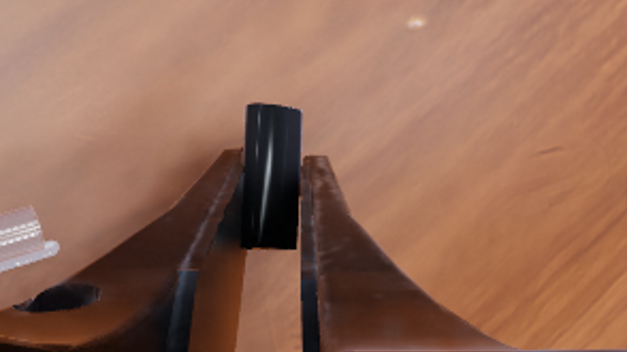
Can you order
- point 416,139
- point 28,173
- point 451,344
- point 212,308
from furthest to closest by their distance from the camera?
1. point 416,139
2. point 28,173
3. point 212,308
4. point 451,344

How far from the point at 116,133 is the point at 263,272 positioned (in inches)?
2.33

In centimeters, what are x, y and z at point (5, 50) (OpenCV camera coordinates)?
(-7.7, -3.2, 16.4)

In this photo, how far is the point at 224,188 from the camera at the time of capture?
12.2cm

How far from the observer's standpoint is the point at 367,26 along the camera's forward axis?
0.647ft

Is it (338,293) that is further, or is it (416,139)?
(416,139)

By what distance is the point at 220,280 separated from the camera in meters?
0.110

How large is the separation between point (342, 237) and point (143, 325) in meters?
0.037

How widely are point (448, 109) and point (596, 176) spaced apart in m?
0.071

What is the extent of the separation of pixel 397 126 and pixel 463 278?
60 millimetres

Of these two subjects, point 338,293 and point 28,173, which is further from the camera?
point 28,173

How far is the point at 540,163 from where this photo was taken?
0.229 meters

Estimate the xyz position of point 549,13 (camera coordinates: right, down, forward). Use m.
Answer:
(0.083, -0.057, 0.221)

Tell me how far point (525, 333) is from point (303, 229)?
0.162 m

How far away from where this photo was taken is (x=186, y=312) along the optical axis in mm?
87

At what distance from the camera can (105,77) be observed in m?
0.173

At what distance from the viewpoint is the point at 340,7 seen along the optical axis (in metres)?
0.193

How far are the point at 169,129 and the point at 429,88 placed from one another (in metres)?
0.084

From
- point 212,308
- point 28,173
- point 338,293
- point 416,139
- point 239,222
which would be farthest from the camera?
point 416,139

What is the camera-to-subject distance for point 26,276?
0.570 ft

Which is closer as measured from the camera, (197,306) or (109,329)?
(109,329)

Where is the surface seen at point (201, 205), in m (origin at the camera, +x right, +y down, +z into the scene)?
(-0.019, 0.005, 0.112)

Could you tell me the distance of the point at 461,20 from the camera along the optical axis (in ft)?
0.684
